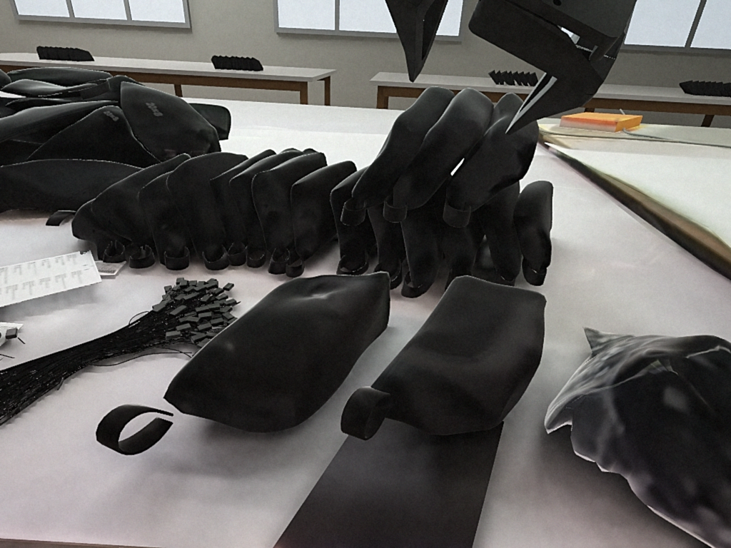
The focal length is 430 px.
- Could you estimate how far point (600, 344) is from the camera?
Options: 228 millimetres | 161 millimetres | 113 millimetres | 323 millimetres
- 323 millimetres
- what depth is point (380, 288) at
Options: 207 millimetres | 523 millimetres | 329 millimetres | 130 millimetres
- 329 millimetres
- What's the length of the vector from point (300, 394) to point (245, 229)?
Options: 564 millimetres | 117 millimetres | 257 millimetres
- 257 millimetres
- depth of the black pouch at (409, 143)
Options: 371 millimetres | 820 millimetres | 551 millimetres | 1219 millimetres
- 371 millimetres
